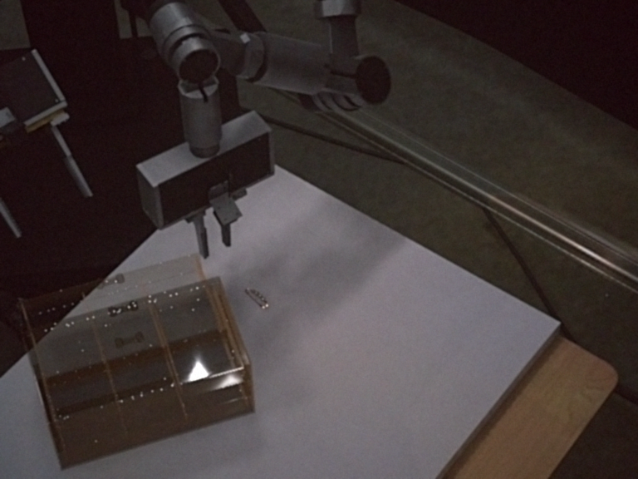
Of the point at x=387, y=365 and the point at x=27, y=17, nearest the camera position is the point at x=387, y=365.
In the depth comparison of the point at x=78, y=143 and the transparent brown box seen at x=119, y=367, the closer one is the transparent brown box seen at x=119, y=367.
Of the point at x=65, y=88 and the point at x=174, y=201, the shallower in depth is the point at x=174, y=201.
